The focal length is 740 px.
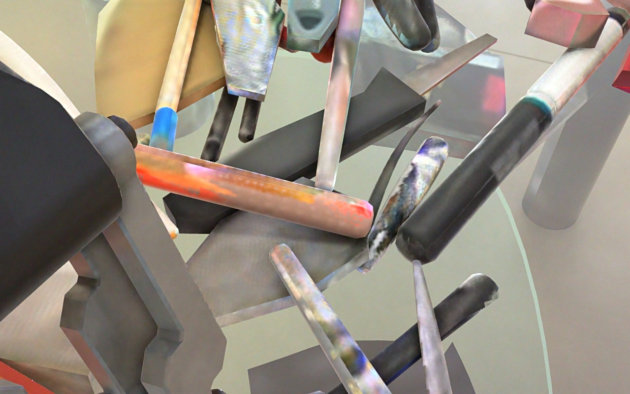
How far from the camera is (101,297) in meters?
0.108

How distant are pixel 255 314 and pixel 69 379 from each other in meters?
0.053

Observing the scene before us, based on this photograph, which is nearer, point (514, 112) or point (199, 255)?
point (199, 255)

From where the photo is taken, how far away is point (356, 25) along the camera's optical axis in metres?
0.271

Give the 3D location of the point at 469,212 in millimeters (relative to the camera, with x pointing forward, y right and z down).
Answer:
(228, 48, 5)

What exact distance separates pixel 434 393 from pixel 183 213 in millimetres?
92

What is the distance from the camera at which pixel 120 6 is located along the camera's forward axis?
295 mm

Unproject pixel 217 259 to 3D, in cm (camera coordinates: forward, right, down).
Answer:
(21.7, -2.9, 1.8)

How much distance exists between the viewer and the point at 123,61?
27.0cm

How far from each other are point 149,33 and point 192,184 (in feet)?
0.317

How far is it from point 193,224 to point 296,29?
82 millimetres

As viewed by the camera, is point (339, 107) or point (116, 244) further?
point (339, 107)

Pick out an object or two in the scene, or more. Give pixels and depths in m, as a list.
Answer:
- thin pinkish rod (339, 114): 0.244 m
- mottled slim rod (427, 171): 0.238 m
- dark grey stick (476, 292): 0.212 m

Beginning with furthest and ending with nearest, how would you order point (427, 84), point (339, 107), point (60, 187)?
point (427, 84), point (339, 107), point (60, 187)

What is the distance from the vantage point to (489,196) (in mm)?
238

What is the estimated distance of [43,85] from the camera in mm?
249

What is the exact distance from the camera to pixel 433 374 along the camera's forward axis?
0.631 ft

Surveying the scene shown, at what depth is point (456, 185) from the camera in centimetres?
22.9
